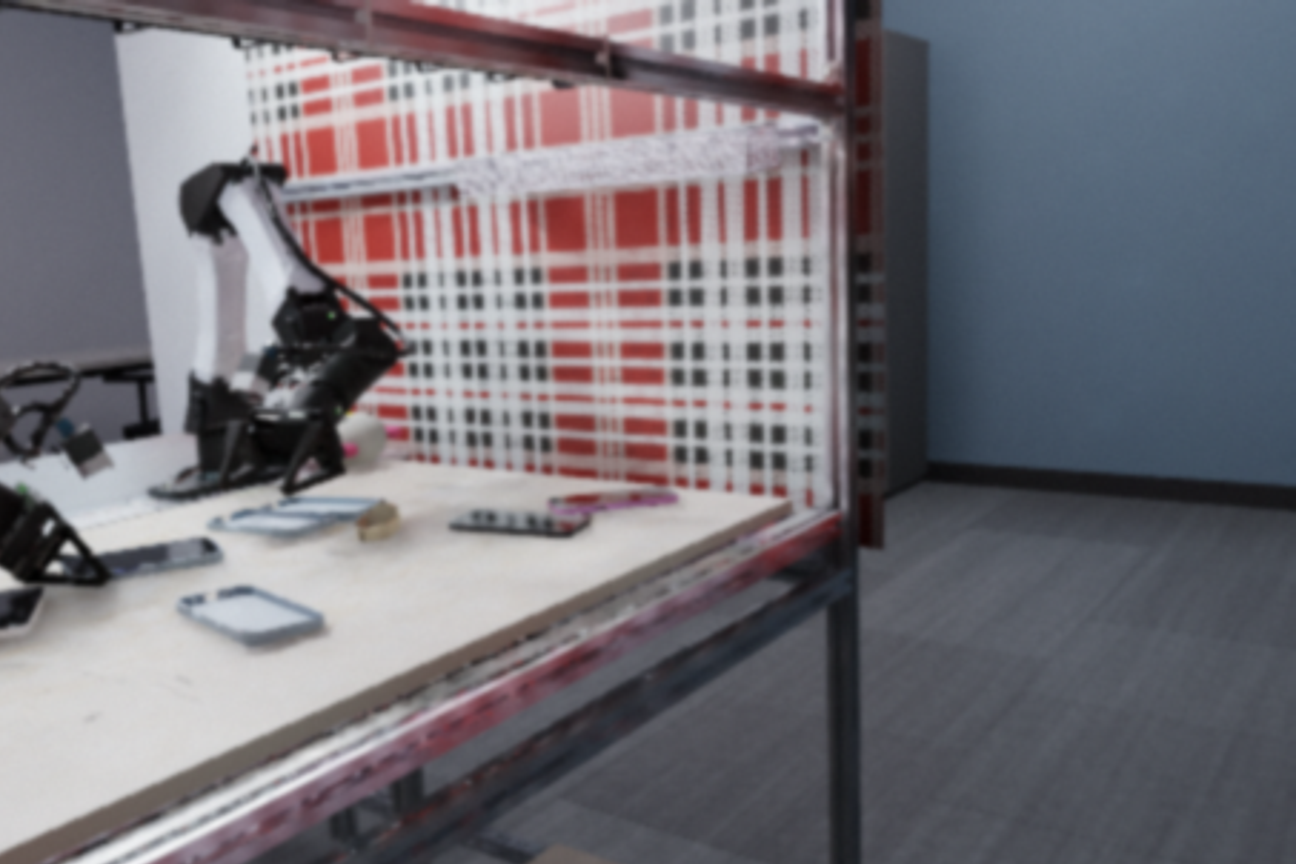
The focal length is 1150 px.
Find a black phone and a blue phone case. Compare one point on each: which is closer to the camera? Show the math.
Black phone: pixel (605, 502), depth ≈ 132.1 cm
Blue phone case: pixel (278, 619), depth ≈ 97.2 cm
Compare the depths: 97.2 < 132.1
Closer: blue phone case
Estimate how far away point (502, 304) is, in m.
1.640
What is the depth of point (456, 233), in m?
1.669
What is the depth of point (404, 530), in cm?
127.8
